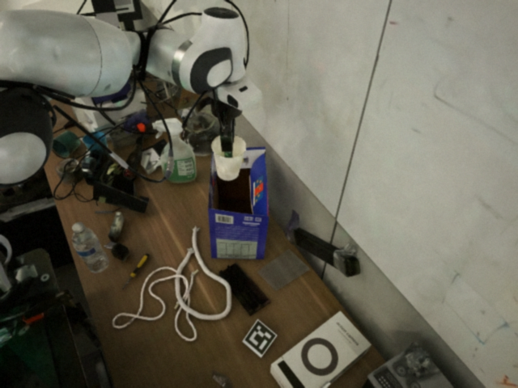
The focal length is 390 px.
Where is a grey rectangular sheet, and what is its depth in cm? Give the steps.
Pixel: (273, 271)
Opposite edges: (274, 258), (291, 281)
Apparent size = √((291 - 274)² + (281 - 258)²) = 29 px
Real size ≈ 8.8 cm
Distance from the camera = focal length · real size / apparent size = 390 · 8.8 / 29 = 118.3 cm
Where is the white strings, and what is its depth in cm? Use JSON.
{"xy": [185, 294], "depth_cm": 108.4}
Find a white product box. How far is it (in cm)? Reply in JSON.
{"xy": [299, 369], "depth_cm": 91.3}
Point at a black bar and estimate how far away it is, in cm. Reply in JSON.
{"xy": [317, 248], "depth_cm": 108.2}
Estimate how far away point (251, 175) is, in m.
1.183
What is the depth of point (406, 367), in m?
0.778
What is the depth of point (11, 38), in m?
0.433
